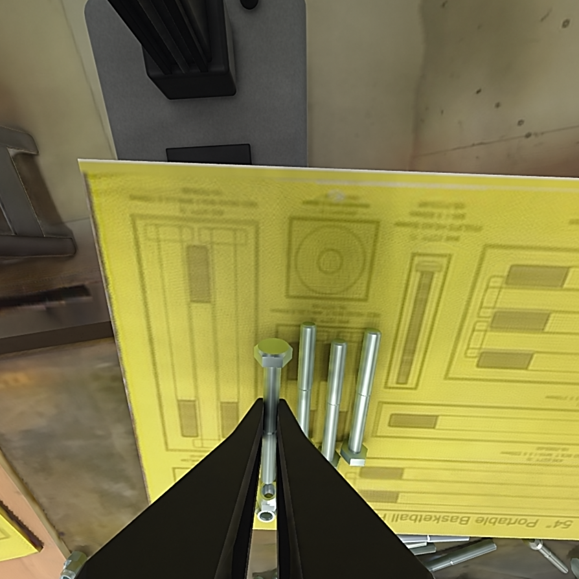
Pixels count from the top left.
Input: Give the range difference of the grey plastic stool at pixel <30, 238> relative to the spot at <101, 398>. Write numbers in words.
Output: five hundred thirty-three millimetres
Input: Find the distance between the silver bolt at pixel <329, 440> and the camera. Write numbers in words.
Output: one hundred sixteen millimetres
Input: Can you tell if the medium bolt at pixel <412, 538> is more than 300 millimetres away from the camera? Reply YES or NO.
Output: NO
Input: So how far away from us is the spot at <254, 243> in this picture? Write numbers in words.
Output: one hundred one millimetres
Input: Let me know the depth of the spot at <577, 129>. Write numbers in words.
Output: seven hundred seventy millimetres
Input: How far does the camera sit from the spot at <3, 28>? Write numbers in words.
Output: six hundred fifty-seven millimetres
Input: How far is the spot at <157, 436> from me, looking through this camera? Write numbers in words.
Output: one hundred twenty-four millimetres
